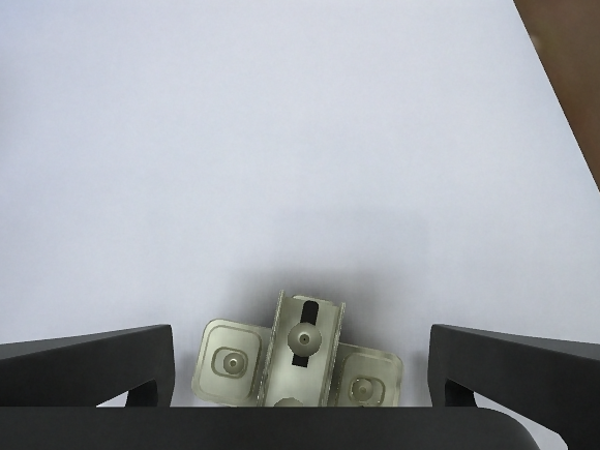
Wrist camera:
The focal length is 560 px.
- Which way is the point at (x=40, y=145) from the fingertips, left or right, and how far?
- 7.5 cm left, roughly.
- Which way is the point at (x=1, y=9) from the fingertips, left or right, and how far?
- 9.0 cm left, roughly.
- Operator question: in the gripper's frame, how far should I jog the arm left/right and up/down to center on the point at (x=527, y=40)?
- The gripper should go 6.6 cm right and 6.9 cm up.
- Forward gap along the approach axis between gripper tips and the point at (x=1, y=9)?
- Close to 6.8 cm.
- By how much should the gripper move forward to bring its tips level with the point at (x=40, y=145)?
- The point at (x=40, y=145): 4.8 cm.
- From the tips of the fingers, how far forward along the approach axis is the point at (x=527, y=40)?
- About 6.2 cm, forward only.
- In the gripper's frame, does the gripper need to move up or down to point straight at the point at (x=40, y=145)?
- In the tool frame, the vertical direction toward the point at (x=40, y=145) is up.
